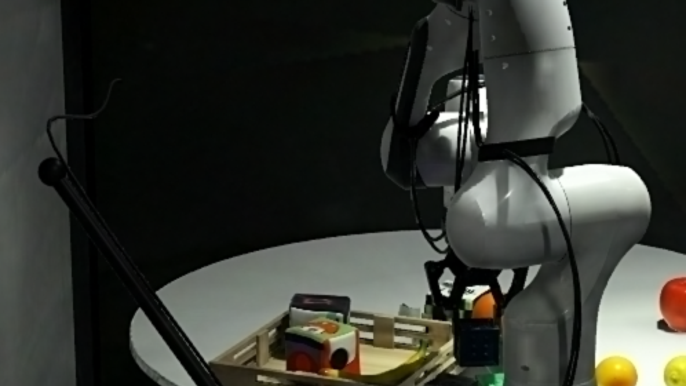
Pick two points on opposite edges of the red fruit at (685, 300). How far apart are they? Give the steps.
Actual size ≈ 7.9 cm
Endpoints: (685, 277), (685, 330)
Size in the image = 330 - 277 = 53 px
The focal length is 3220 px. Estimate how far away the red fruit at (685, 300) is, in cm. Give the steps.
Depth = focal length × actual size / size in the image = 3220 × 7.9 / 53 = 480.0 cm
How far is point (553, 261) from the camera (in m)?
3.799
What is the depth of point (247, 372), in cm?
445.4
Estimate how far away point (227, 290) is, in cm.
497.6
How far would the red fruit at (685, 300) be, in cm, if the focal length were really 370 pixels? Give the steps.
Depth = focal length × actual size / size in the image = 370 × 7.9 / 53 = 55.2 cm
